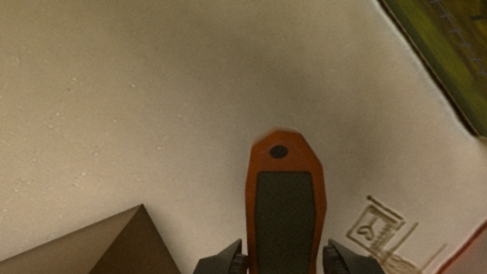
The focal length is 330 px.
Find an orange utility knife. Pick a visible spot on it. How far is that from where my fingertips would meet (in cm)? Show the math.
Where the fingertips would meet: pixel (284, 244), depth ≈ 14.9 cm
Orange utility knife: pixel (281, 165), depth ≈ 12.7 cm
Forward = object depth - fingertip depth = 12.7 - 14.9 = -2.2 cm
Right of the fingertips ≈ -0.2 cm
Down from the fingertips ≈ -3.7 cm
Straight-line distance = sqrt(forward^2 + right^2 + down^2) = sqrt((-2.2)^2 + (-0.2)^2 + (-3.7)^2) = 4.3 cm
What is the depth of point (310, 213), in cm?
13.3
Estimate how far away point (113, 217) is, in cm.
22.2
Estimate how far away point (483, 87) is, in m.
0.177
